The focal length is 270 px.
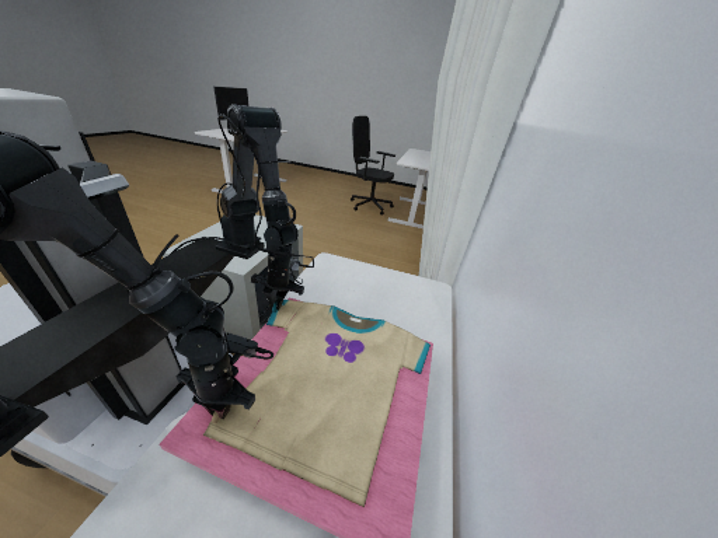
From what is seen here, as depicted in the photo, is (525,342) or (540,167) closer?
(525,342)

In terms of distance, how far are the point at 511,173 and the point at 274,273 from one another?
0.711 m

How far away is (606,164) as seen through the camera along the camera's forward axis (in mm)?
344

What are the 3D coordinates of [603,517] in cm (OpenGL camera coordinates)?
(20.8, -21.1, -22.7)

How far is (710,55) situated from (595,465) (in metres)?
0.386

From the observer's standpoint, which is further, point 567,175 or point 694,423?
point 567,175

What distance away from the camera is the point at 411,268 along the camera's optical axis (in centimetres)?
260.2

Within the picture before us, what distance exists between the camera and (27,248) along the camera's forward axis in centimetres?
54.4

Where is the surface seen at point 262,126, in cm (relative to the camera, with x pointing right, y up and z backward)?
(-20.8, 30.8, -57.8)

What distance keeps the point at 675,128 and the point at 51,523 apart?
1.858 m

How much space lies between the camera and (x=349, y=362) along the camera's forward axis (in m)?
0.659

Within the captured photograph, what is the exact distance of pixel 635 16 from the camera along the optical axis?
36.3 centimetres

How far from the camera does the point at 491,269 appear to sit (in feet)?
2.321

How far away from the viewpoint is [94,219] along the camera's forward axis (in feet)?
0.906

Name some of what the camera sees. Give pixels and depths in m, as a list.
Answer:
- board (192, 447): 0.479 m

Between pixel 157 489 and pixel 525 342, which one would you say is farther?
pixel 157 489

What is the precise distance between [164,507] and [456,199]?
3.775 feet

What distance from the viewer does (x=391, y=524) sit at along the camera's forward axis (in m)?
0.423
